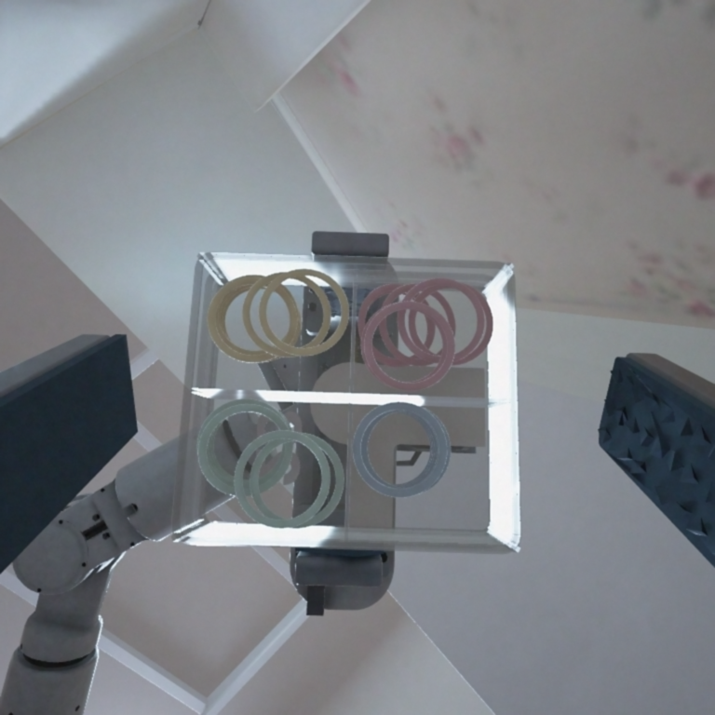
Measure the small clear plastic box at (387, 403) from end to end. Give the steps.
Actual span ≈ 7.2 cm
Opposite edges: (182, 397), (518, 408)
Span in pixels = sqrt((518 - 182)^2 + (408 - 397)^2) = 336 px
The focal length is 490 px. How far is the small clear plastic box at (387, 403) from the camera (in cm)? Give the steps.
Depth = focal length * actual span / span in pixels = 490 * 7.2 / 336 = 10.5 cm
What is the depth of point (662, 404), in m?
0.08
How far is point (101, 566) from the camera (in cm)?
44.2
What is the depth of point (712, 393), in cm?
7.3
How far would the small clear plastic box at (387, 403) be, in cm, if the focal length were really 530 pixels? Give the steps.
Depth = focal length * actual span / span in pixels = 530 * 7.2 / 336 = 11.4 cm
